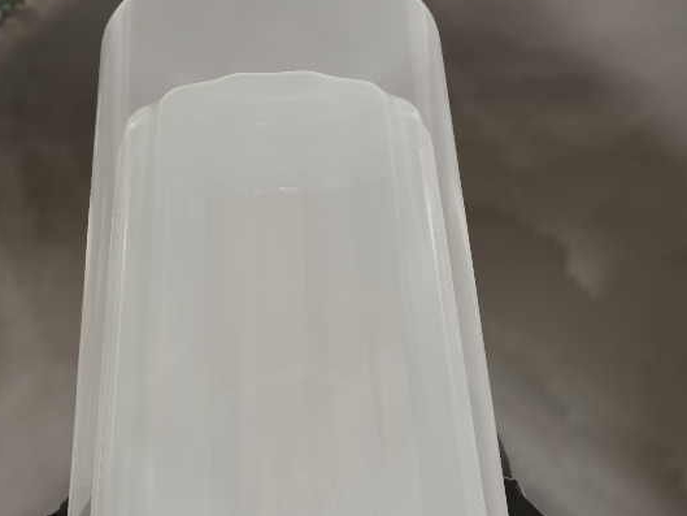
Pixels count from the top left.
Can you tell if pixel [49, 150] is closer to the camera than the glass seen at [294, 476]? no
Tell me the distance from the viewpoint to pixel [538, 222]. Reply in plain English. The depth is 132 millimetres.
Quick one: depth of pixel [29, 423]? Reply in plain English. 118 millimetres or so.
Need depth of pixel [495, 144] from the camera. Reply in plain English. That's 132 millimetres.
